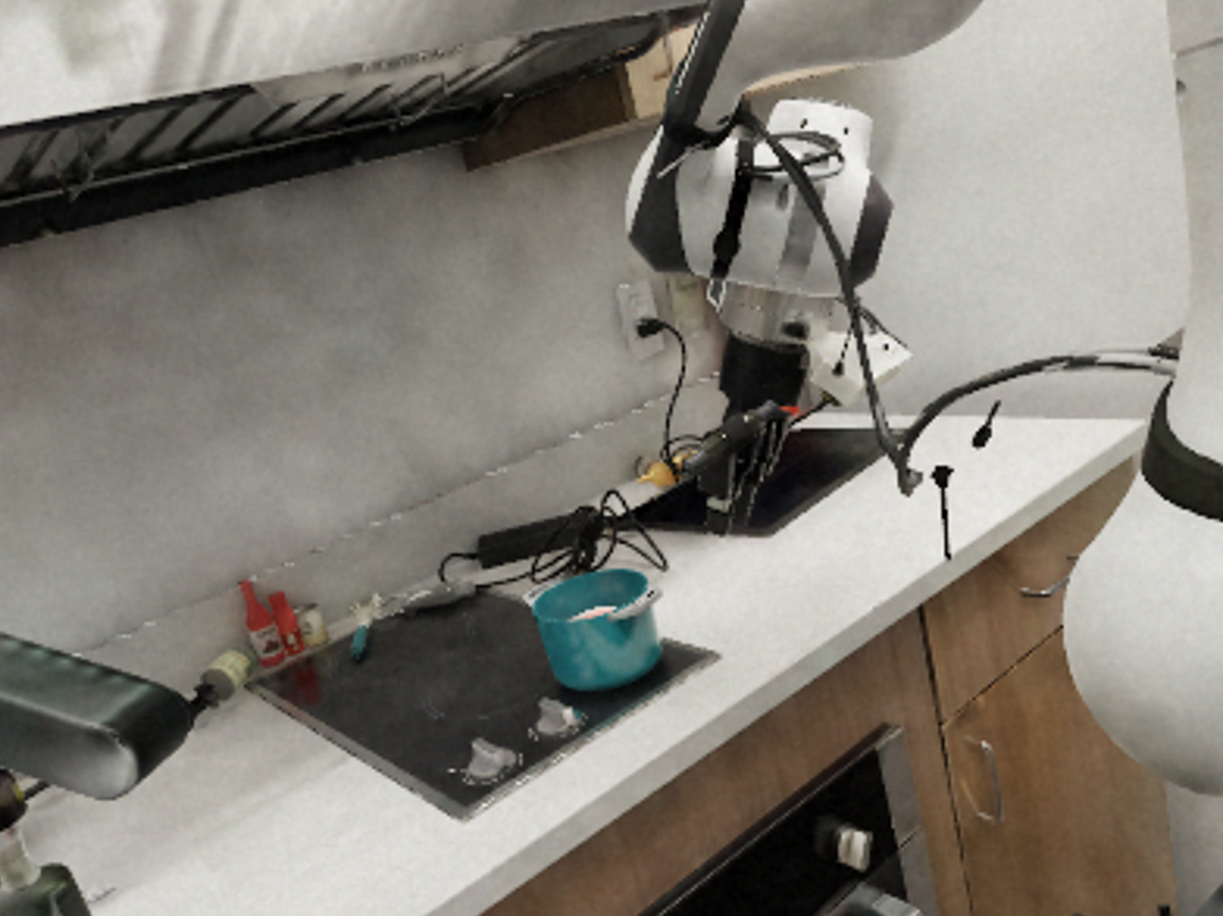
the blue pot at <620, 651> width, estimated	106 mm
depth to the blue pot at <620, 651>	989 mm
